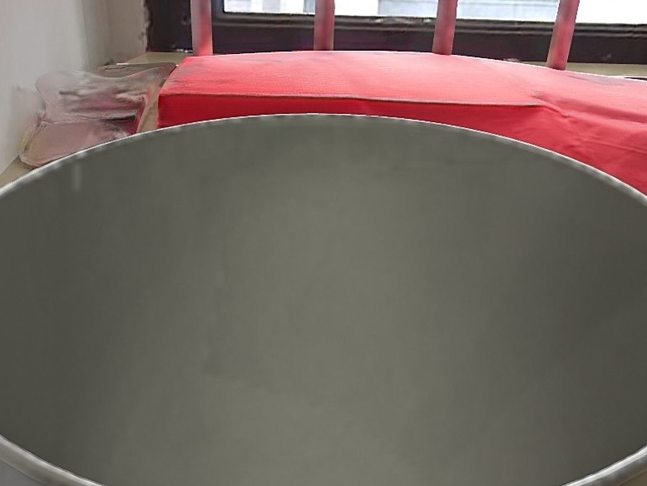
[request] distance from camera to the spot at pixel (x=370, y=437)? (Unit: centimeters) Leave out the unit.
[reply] 13.3
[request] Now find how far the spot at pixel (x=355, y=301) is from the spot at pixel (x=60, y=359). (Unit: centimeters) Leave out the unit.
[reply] 4.9
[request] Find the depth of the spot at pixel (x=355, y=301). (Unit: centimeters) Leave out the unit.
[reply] 11.9
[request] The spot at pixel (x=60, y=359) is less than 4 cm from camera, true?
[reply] No.
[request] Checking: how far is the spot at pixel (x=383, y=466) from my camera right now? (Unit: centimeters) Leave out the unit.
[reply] 13.5
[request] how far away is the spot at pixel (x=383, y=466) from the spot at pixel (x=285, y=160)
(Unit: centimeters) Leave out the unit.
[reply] 6.6
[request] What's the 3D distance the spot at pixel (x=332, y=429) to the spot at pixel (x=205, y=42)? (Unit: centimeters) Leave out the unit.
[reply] 67.4
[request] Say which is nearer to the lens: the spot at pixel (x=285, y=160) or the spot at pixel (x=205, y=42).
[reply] spot at pixel (x=285, y=160)
